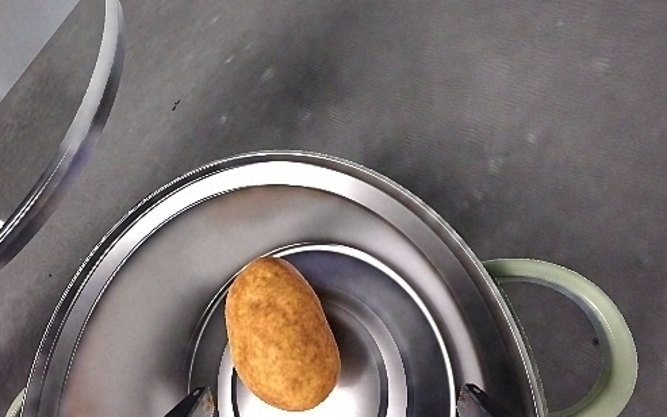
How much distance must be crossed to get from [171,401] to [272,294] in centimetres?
12.6

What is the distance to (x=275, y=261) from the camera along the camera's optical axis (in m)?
0.22

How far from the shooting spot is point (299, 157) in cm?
17.7

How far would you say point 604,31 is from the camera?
30.7 centimetres

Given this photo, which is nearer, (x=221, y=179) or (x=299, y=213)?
(x=221, y=179)

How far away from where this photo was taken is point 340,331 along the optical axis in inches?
9.12

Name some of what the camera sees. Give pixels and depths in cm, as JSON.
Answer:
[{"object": "brown potato", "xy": [272, 347], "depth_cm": 18.5}]

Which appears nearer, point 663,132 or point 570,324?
point 570,324

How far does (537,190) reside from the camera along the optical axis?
275 millimetres

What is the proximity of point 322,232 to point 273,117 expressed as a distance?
0.18m

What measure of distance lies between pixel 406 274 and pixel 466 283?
0.301 ft

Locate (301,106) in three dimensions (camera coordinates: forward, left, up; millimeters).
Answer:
(371, 36, 101)

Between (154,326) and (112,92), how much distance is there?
0.492 ft

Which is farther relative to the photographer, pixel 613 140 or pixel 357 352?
pixel 613 140

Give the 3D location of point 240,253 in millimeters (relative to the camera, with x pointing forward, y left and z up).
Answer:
(258, 70, -35)

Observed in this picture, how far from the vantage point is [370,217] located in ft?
0.56

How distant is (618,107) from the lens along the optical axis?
0.28 metres

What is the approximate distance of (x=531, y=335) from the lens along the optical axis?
0.791ft
